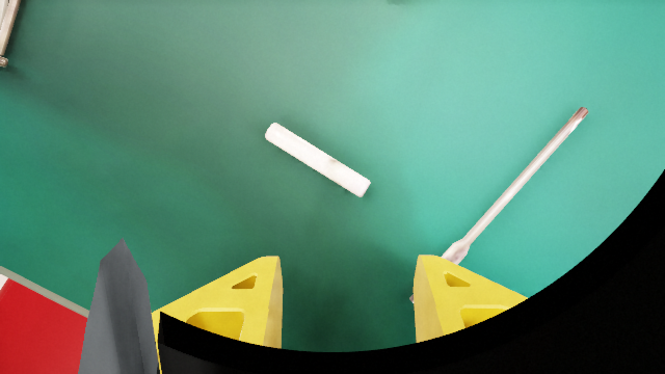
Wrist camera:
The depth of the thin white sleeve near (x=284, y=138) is 5.3 inches.
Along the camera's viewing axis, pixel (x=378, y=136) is 5.5 inches out.
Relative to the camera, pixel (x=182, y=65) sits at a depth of 5.6 inches.
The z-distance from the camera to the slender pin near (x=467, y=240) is 5.3 inches.
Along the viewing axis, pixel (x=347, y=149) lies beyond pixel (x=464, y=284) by 1.6 inches.
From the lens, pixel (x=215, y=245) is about 5.7 inches away.
